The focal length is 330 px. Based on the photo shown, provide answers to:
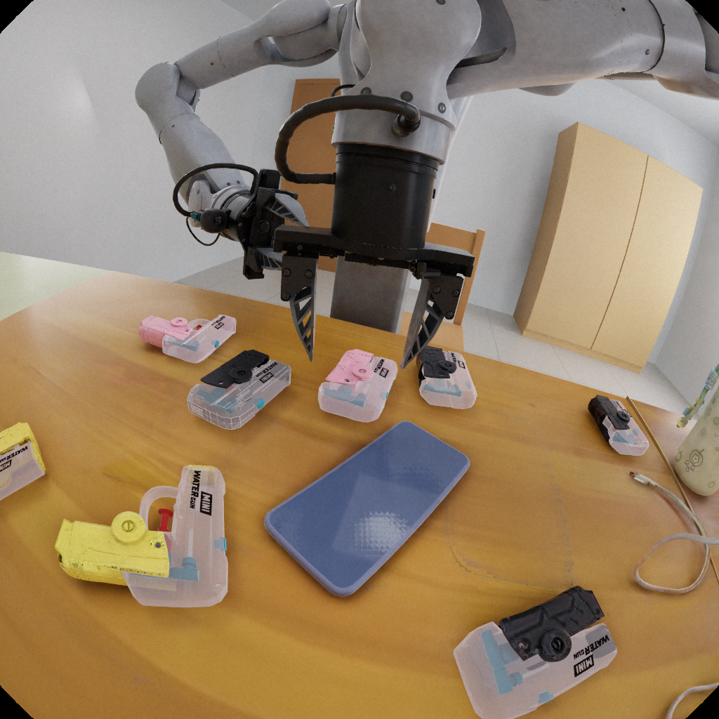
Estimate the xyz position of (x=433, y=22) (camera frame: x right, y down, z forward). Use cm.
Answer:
(3.9, -17.9, 11.0)

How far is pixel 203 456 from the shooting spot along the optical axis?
0.23m

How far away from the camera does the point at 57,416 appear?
0.718 feet

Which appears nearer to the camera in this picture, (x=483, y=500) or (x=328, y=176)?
(x=328, y=176)

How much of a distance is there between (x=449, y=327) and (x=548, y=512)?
3.867 feet

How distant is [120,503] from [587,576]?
0.34 metres

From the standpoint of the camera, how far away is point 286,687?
0.10 metres

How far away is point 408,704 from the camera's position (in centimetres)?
10.1

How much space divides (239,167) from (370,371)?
0.999 ft

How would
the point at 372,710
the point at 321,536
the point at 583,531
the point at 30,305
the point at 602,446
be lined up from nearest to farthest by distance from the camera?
the point at 372,710, the point at 321,536, the point at 583,531, the point at 602,446, the point at 30,305

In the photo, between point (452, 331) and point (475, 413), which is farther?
point (452, 331)

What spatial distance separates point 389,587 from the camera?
16.5cm

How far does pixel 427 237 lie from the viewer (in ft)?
4.20

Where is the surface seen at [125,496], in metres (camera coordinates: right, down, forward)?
(-0.163, 0.095, 0.180)

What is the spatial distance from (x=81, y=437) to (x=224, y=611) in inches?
7.56

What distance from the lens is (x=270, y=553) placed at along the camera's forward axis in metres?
0.17

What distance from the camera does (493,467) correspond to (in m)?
0.27
